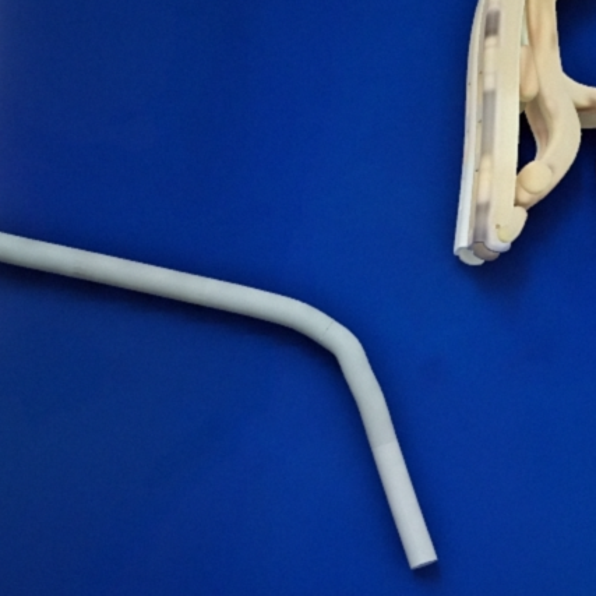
The depth of the folded hanger @ (504, 77) is 28.1 cm.
The distance from the camera to the spot at (16, 524) is 25.9 cm.
From the lens, the light grey cable @ (69, 265) is about 26.7 cm away.
The spot at (34, 24) has a depth from the camera of 29.6 cm.
distance from the folded hanger @ (504, 77) to the spot at (134, 50) is roughly 11.0 cm
The camera sees the spot at (278, 589) at a depth of 26.1 cm.
The distance between the lens and the spot at (371, 314) is 28.2 cm.
